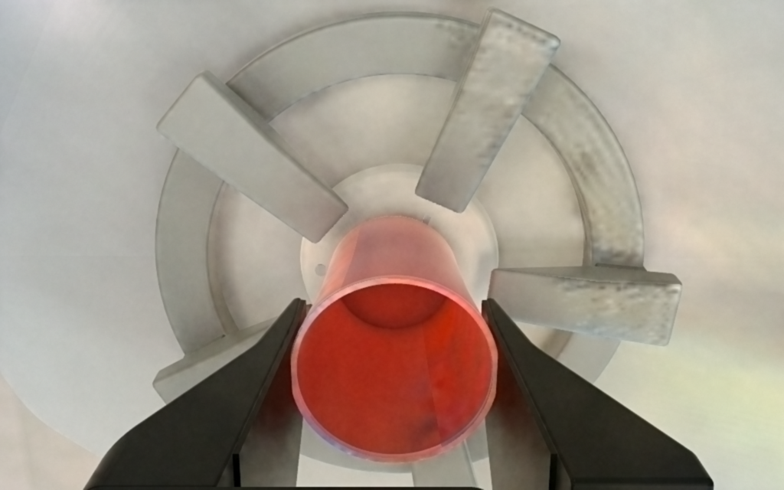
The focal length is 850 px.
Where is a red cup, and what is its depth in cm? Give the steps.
Pixel: (375, 325)
Edge pixels: (336, 248), (435, 455)
Size in pixels = sqrt((435 - 336)**2 + (455 - 248)**2) = 229 px
Real size ~ 5.5 cm
Depth = focal length * real size / size in pixels = 850 * 5.5 / 229 = 20.4 cm
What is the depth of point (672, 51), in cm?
21.8
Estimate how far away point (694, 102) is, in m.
0.223
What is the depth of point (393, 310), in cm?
22.5
